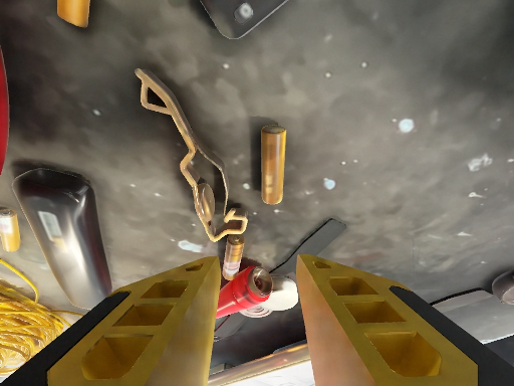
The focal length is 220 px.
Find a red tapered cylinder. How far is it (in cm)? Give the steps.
Position in the image: (240, 291)
Opposite edges: (234, 279), (249, 308)
Size in the image = √((249 - 234)² + (308 - 279)²) = 33 px
Physical size ≈ 2.7 cm
Distance = focal length × physical size / size in the image = 220 × 2.7 / 33 = 18.0 cm
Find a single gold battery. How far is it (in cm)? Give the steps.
Position in the image: (272, 193)
Opposite edges: (273, 124), (273, 204)
Size in the image = 204 - 124 = 80 px
Physical size ≈ 5.0 cm
Distance = focal length × physical size / size in the image = 220 × 5.0 / 80 = 13.8 cm
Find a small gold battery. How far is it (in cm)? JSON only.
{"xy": [13, 239], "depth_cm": 18.0}
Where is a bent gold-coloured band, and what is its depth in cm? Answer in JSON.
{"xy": [205, 199], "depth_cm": 13.7}
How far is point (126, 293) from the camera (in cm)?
6.3
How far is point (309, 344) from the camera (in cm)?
7.8
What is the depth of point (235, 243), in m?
0.170
